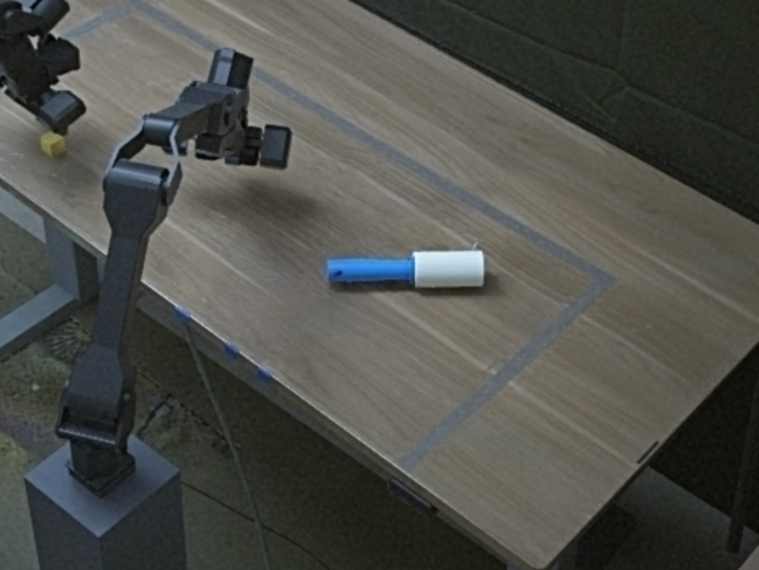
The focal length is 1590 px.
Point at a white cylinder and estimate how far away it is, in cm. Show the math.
Pixel: (465, 267)
Opposite edges: (416, 265), (483, 263)
Size in pixels = sqrt((483 - 416)^2 + (265 - 263)^2) = 67 px
Physical size ≈ 9.5 cm
Distance from the camera = focal length * physical size / size in pixels = 1590 * 9.5 / 67 = 225.4 cm
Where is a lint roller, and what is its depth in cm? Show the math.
Pixel: (363, 270)
Opposite edges: (327, 269), (416, 269)
Size in pixels = 416 - 327 = 89 px
Physical size ≈ 12.5 cm
Distance from the camera = focal length * physical size / size in pixels = 1590 * 12.5 / 89 = 223.3 cm
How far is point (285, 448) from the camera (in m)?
2.989
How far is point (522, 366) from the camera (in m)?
2.159
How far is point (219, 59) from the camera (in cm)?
220.0
